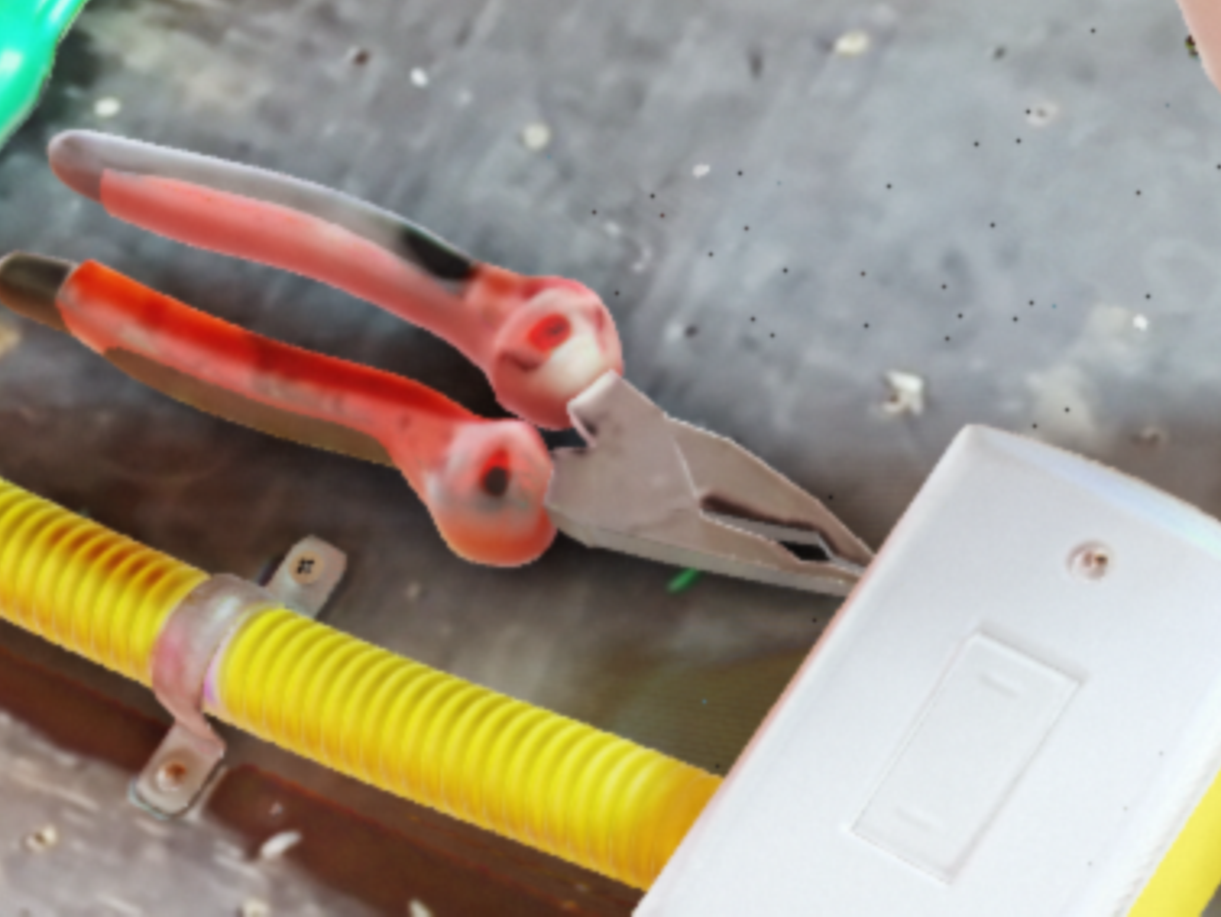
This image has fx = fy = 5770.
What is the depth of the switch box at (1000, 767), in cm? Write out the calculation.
Physical size ≈ 8.3 cm
Opposite edges: (816, 644), (1204, 903)
Apparent size = √((1204 - 816)² + (903 - 644)²) = 467 px
Distance = focal length · physical size / apparent size = 5770 · 8.3 / 467 = 102.6 cm
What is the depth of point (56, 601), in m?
1.101
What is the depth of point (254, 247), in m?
1.129
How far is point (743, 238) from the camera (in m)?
1.129
